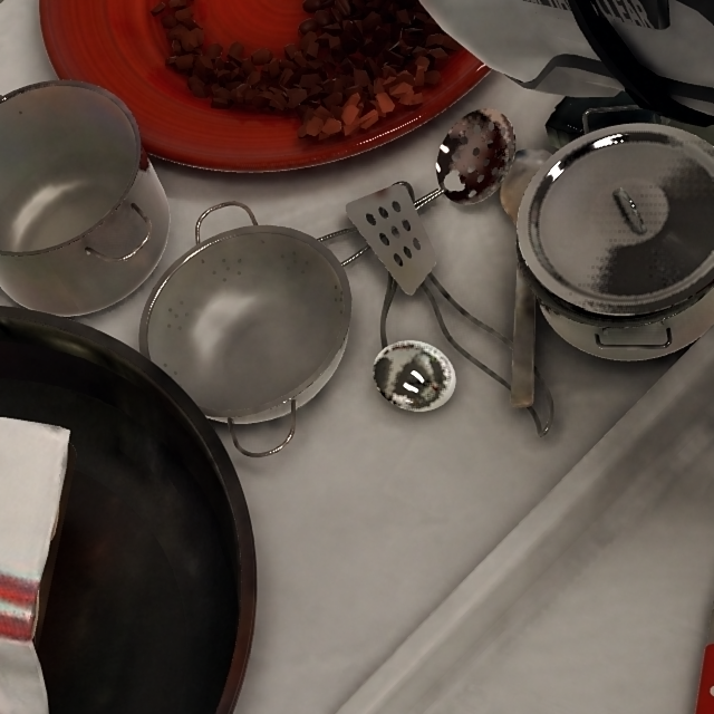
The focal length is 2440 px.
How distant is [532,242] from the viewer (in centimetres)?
105.1

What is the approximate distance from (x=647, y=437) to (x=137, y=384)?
22.1 centimetres

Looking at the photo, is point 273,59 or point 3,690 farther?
point 273,59

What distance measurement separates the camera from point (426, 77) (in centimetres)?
112.9

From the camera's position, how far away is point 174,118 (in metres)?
1.16

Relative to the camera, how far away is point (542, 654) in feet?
3.25

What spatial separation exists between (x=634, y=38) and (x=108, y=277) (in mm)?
598

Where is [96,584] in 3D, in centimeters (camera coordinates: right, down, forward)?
(-11.3, 9.8, 105.8)

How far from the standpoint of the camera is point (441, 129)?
3.759ft

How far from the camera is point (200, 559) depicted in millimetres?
1048

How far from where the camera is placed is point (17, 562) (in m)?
0.99

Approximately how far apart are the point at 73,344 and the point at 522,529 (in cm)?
21.8

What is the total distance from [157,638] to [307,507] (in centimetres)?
8.6

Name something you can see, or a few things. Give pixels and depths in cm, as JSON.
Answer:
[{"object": "small utensil", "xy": [363, 206], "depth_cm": 112.1}, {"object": "slotted spoon", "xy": [491, 180], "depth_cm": 111.7}, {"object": "metal container", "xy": [285, 311], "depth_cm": 110.1}, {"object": "ladle", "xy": [427, 373], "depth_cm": 106.1}]

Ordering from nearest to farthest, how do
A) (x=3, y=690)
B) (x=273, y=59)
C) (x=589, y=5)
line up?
(x=589, y=5) → (x=3, y=690) → (x=273, y=59)

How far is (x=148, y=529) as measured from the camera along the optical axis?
1.07 m

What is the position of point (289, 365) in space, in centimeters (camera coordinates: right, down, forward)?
(-3.0, 0.4, 108.7)

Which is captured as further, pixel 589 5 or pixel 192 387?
pixel 192 387
